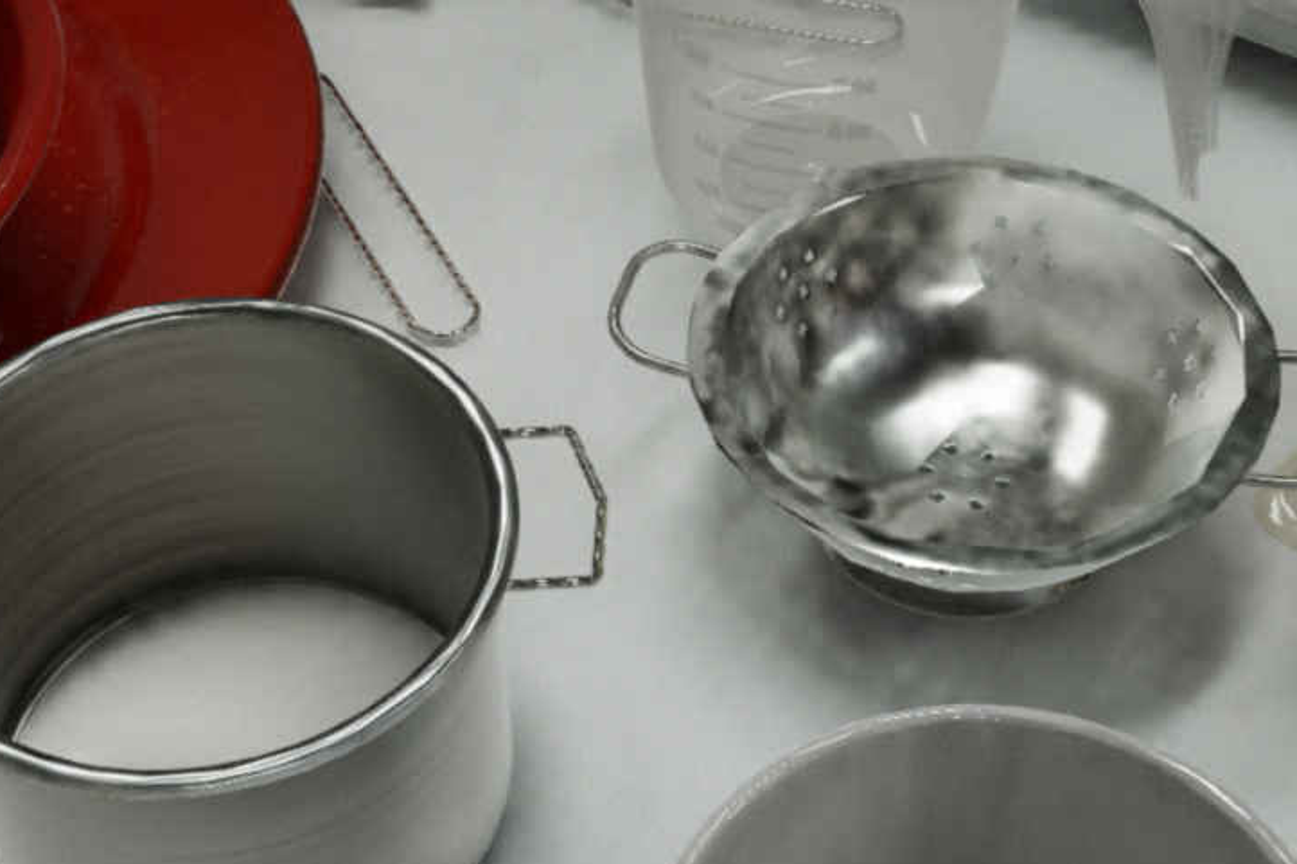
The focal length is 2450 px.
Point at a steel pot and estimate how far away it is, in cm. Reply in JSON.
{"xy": [275, 507], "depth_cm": 43.3}
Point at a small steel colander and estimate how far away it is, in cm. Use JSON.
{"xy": [847, 444], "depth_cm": 45.2}
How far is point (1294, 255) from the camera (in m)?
0.493
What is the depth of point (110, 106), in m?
0.526
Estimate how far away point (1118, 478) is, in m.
0.440
